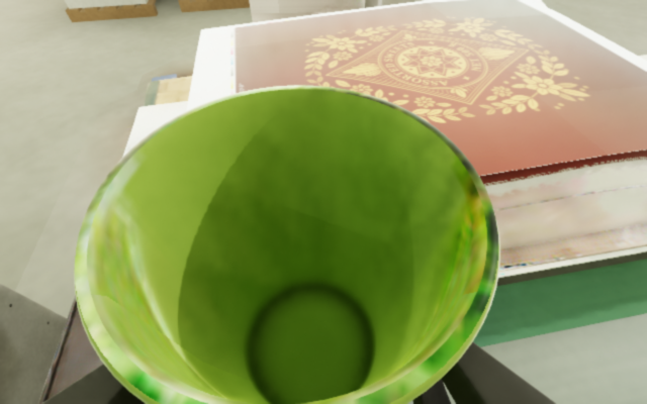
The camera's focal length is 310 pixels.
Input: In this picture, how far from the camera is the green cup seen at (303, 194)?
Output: That's 4.1 inches.
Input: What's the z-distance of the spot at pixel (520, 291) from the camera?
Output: The camera is 13.6 inches from the spot at pixel (520, 291).
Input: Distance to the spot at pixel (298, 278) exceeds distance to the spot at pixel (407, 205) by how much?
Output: 2.4 inches.
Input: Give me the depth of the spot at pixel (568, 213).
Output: It's 11.9 inches away.
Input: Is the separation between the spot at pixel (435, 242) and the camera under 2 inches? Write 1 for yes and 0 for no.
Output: 0
